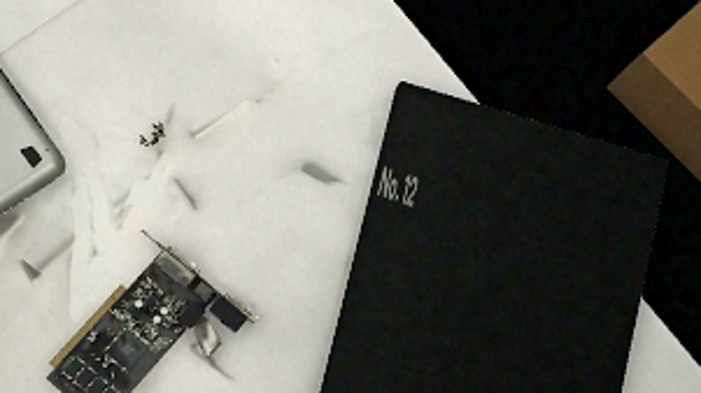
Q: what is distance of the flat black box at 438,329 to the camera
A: About 101.9 cm from the camera.
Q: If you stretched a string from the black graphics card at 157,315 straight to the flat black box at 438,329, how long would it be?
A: It's about 25.1 cm.
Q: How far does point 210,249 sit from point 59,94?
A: About 20.6 cm.
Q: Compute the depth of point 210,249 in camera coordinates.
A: Somewhere near 101.6 cm.
